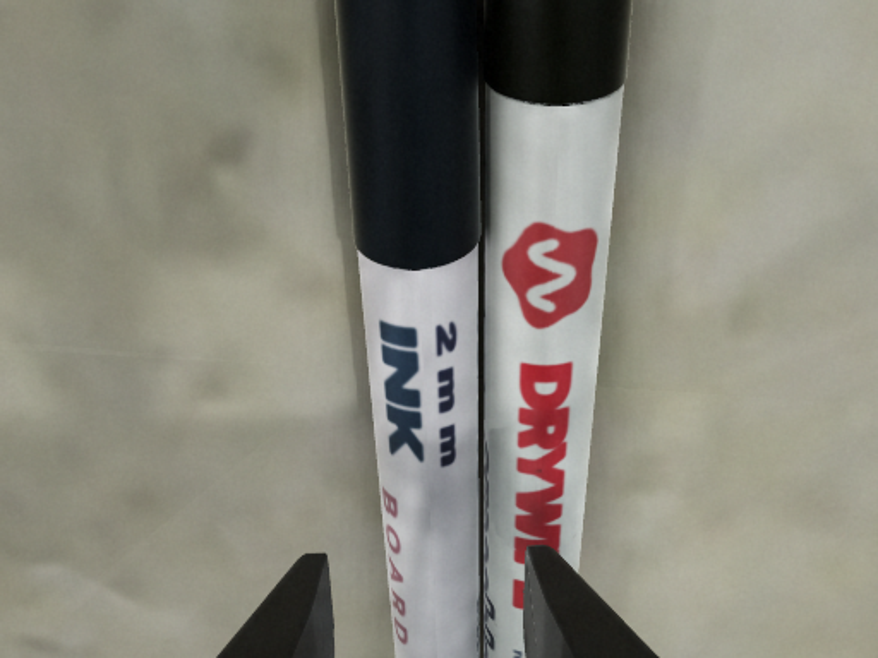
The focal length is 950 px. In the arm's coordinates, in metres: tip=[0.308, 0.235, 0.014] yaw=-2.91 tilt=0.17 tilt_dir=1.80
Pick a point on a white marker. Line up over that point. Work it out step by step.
White marker: pixel (436, 374)
Spot straight below the gripper: (424, 500)
Error right in the picture ~ 0.002 m
Error up in the picture ~ 0.022 m
Picture right, in the arm's axes = (cos(yaw), sin(yaw)) = (cos(-2.91), sin(-2.91)) = (-0.973, -0.230)
Picture up, in the arm's axes = (-sin(yaw), cos(yaw)) = (0.230, -0.973)
Move = error right * picture right + error up * picture up = 0.002 * (-0.973, -0.230) + 0.022 * (0.230, -0.973) = (0.003, -0.022) m
New position = tip + move = (0.308, 0.235) + (0.003, -0.022) = (0.311, 0.213) m
Length of the move = sqrt(0.003**2 + (-0.022)**2) = 0.022 m
Lined up to begin with (within 0.02 m)? 0.022 >= 0.02, so no
